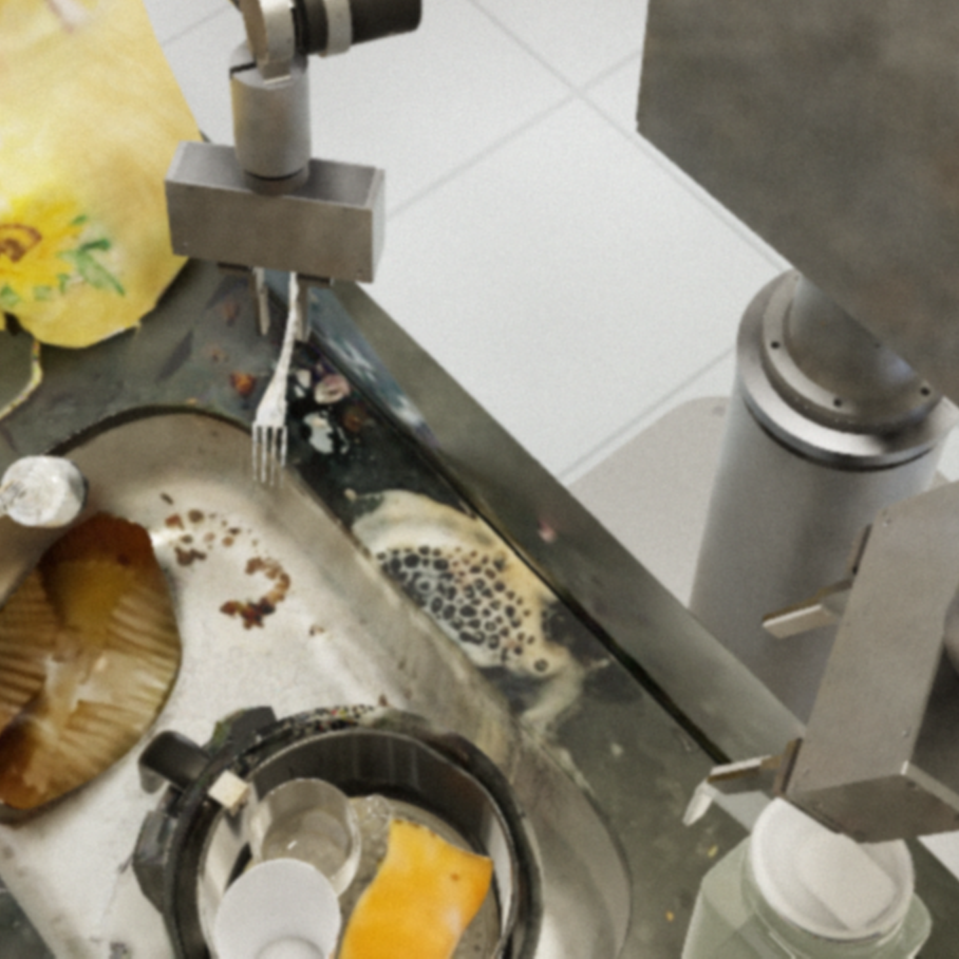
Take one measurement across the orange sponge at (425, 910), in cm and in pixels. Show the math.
Physical size ≈ 7.2 cm
Endpoints: (368, 886), (465, 928)
Size in pixels = √((465 − 368)² + (928 − 886)²) = 106 px
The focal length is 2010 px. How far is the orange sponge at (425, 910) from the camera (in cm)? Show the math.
Distance from the camera = focal length × physical size / size in pixels = 2010 × 7.2 / 106 = 136.5 cm
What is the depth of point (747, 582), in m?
1.578
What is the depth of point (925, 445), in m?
1.377
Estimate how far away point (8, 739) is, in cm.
148.1
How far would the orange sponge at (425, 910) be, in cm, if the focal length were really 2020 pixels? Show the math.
Distance from the camera = focal length × physical size / size in pixels = 2020 × 7.2 / 106 = 137.2 cm
